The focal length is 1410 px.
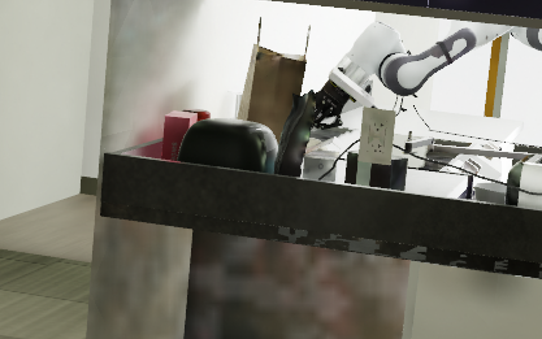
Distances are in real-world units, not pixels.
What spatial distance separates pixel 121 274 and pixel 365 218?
0.650 m

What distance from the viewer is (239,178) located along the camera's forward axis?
295.5cm

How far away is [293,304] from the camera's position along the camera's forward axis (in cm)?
366.7

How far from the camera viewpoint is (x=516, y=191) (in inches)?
111.61

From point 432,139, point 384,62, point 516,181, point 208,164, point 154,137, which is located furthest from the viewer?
point 432,139

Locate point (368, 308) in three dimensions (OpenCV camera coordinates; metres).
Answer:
(0.250, 0.358, 3.616)

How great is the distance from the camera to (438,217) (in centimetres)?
285.0

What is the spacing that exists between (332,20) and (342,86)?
1.563 meters

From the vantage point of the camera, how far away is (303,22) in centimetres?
462.3

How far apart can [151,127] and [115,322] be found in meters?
0.459

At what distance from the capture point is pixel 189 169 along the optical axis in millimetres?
2983

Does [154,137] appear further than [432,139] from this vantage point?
No

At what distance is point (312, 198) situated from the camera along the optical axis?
2.917 meters

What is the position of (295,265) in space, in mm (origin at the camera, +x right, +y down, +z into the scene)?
(64, 249, 3653)

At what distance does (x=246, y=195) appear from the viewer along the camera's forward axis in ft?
9.696

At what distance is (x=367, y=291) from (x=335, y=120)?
1.468 feet

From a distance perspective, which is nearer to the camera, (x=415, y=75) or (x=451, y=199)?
(x=451, y=199)

